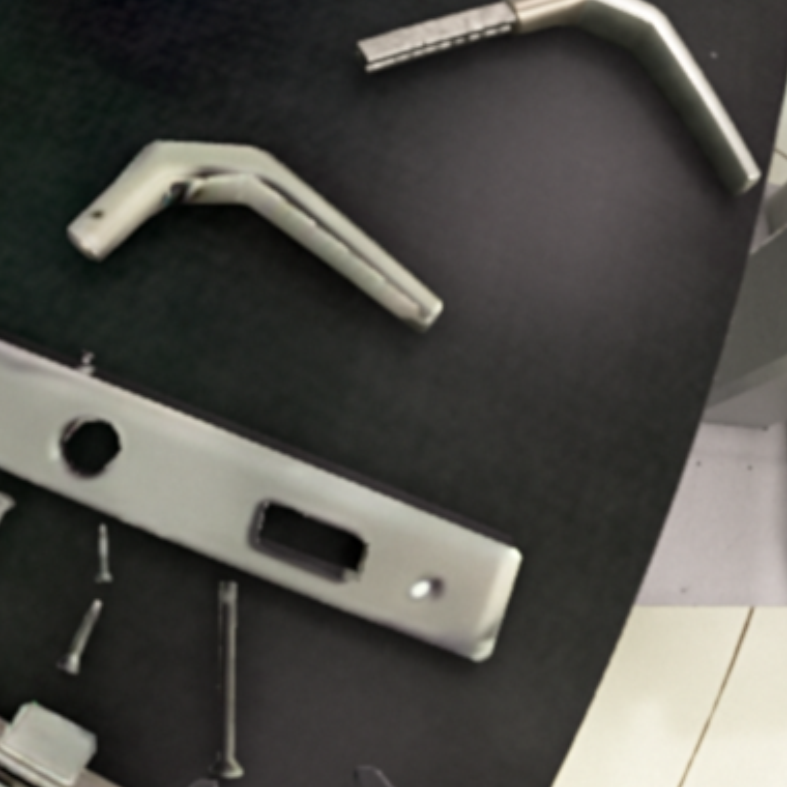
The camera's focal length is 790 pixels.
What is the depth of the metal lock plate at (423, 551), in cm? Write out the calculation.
Actual span ≈ 3.0 cm
Opposite edges: (163, 536), (209, 424)
Span in pixels = √((209 - 163)² + (536 - 424)²) = 121 px
Depth = focal length · actual span / span in pixels = 790 · 3.0 / 121 = 19.6 cm
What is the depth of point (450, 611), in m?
0.19
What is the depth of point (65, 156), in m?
0.21
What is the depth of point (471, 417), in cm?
20.4
